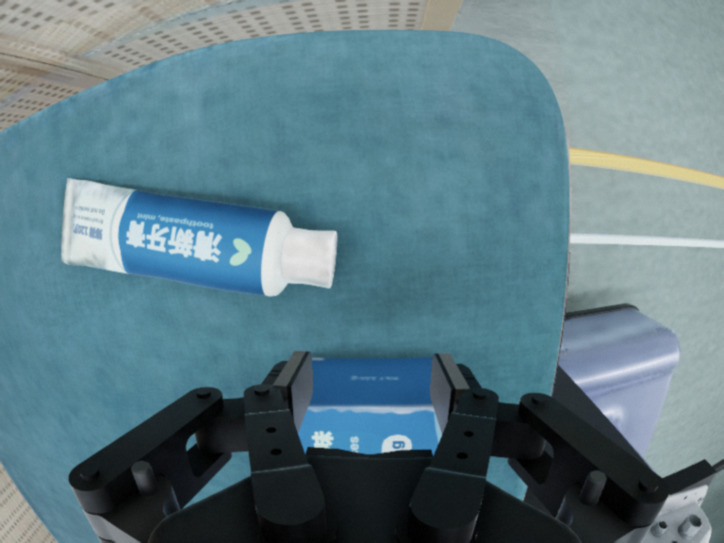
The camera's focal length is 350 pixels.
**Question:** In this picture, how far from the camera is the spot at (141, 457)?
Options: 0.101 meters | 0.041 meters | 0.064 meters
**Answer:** 0.064 meters

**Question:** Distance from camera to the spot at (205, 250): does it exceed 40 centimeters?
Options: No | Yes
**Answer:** No

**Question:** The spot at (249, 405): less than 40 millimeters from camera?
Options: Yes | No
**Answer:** No

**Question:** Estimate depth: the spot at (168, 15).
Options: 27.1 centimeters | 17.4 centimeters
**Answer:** 27.1 centimeters

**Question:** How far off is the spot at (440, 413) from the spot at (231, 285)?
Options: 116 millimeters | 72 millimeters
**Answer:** 116 millimeters

